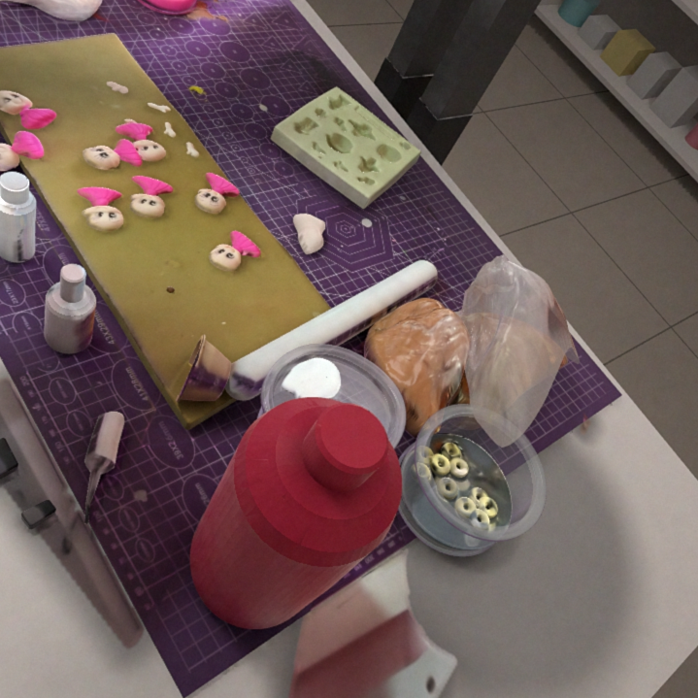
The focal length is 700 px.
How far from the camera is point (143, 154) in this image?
56.1 centimetres

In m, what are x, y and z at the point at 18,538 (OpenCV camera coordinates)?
(-0.184, 0.106, 0.389)

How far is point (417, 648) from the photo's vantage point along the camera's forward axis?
17.22 inches

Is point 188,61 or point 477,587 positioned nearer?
point 477,587

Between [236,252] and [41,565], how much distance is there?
260mm

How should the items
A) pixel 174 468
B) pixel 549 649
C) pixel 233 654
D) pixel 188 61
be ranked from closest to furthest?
pixel 233 654 → pixel 174 468 → pixel 549 649 → pixel 188 61

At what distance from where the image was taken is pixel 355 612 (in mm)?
436

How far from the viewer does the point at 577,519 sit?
539 mm

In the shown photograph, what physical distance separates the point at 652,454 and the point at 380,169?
0.355 metres

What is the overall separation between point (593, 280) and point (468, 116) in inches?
41.35

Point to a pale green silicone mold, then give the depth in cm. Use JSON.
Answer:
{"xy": [365, 171], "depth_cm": 65.9}

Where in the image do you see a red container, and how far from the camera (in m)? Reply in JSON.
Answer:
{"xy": [259, 530], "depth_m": 0.308}

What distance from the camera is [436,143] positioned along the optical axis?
3.642ft

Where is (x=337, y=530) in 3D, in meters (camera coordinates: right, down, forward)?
(-0.005, 0.079, 0.305)

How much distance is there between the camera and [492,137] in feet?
7.277

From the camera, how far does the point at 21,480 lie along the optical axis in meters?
0.406

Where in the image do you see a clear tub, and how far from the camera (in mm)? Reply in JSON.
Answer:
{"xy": [419, 504], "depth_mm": 461}

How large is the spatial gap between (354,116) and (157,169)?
222mm

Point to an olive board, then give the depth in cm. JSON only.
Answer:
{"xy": [55, 70], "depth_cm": 58.2}

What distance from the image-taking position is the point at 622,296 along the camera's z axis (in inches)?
78.94

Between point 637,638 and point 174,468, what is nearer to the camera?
point 174,468
